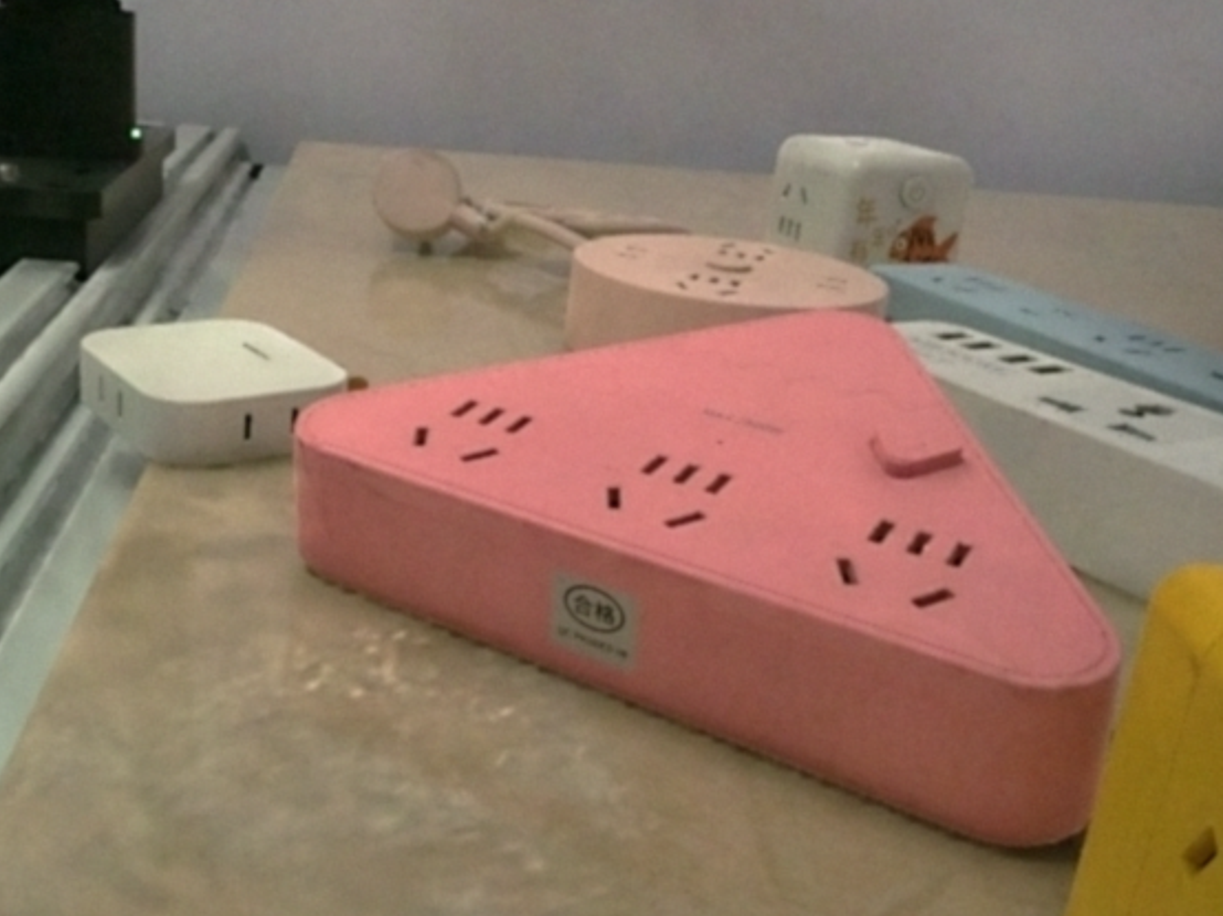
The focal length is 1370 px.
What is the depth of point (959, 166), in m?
0.532
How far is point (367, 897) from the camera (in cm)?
18.4
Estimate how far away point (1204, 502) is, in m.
0.278
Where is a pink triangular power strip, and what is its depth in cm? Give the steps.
Pixel: (603, 488)
Endpoints: (428, 379), (1123, 657)
Span in the image = √((1123 - 428)² + (657 - 379)²) = 749 px
Actual span ≈ 13.7 cm
Depth = focal length × actual span / span in the image = 1370 × 13.7 / 749 = 25.1 cm
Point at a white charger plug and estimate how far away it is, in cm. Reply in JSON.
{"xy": [175, 369], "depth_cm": 34.0}
